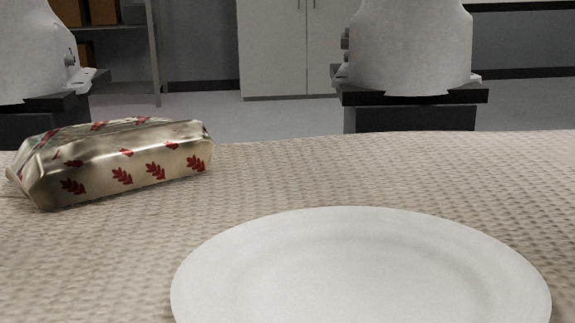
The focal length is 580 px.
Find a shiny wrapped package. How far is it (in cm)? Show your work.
Location: (116, 150)
Endpoints: (9, 179), (207, 132)
Span in the image = √((207 - 9)² + (179 - 132)²) = 204 px
True span ≈ 15.4 cm
Distance = focal length × true span / span in the image = 580 × 15.4 / 204 = 43.8 cm
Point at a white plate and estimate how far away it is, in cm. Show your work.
Location: (292, 315)
Endpoints: (170, 302), (551, 302)
Span in the image = 551 - 170 = 381 px
True span ≈ 16.8 cm
Distance = focal length × true span / span in the image = 580 × 16.8 / 381 = 25.6 cm
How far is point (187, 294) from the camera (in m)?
0.268
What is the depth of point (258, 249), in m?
0.328
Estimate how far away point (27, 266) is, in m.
0.327
